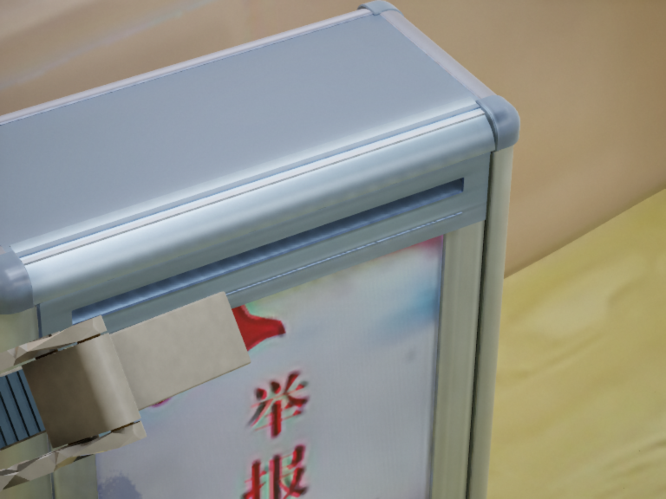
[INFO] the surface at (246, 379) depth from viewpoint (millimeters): 808
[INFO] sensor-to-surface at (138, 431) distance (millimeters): 528
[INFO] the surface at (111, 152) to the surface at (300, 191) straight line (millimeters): 69
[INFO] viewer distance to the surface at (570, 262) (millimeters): 1199
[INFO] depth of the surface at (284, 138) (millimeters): 790
